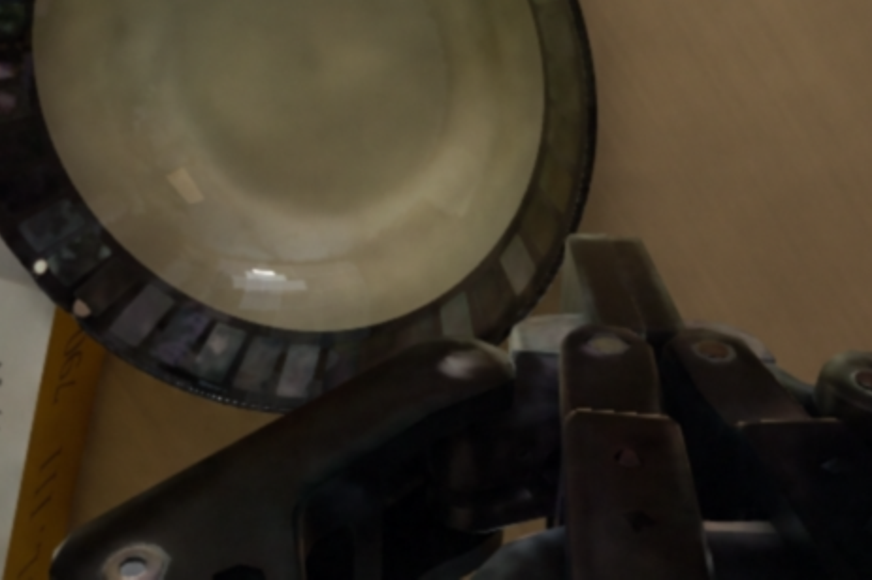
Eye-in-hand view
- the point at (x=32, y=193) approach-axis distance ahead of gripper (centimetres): 14.0
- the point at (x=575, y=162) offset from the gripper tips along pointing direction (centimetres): 9.3
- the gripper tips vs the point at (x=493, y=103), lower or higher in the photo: lower
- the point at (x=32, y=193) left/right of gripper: left
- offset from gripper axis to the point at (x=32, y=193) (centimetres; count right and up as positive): [-16.2, -3.5]
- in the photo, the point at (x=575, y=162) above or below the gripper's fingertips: above
